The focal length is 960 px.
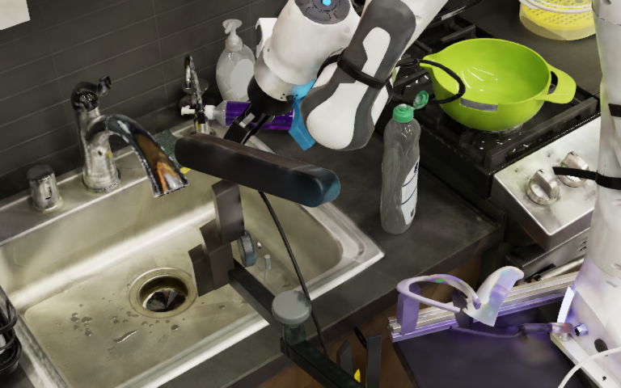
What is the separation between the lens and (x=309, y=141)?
1.34 metres

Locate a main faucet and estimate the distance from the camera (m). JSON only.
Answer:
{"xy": [95, 126], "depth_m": 1.502}

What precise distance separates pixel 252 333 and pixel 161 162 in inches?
10.96

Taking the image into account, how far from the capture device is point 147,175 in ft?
4.53

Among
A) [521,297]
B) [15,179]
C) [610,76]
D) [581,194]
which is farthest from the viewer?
[15,179]

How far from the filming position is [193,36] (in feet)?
5.75

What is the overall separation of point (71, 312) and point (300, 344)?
31.28 inches

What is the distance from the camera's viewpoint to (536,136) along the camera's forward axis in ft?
5.12

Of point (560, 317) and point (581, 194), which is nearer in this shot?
point (560, 317)

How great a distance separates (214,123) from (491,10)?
580 millimetres

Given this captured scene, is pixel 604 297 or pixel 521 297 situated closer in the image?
pixel 604 297

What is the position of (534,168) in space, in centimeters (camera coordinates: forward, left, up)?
(153.1, -35.8, 4.1)

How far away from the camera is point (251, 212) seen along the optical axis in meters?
1.75

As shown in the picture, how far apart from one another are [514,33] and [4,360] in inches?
42.11

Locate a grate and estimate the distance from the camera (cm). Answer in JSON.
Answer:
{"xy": [578, 107], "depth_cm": 160.2}

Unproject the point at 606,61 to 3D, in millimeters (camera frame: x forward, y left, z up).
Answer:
(1037, -320, 143)

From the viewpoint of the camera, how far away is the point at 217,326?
5.132 ft

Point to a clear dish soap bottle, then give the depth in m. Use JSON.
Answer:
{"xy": [401, 209], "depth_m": 1.488}

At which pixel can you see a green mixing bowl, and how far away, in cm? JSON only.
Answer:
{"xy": [500, 82], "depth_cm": 161.9}

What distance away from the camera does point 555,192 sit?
1.48 meters

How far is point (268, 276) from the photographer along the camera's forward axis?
1644mm
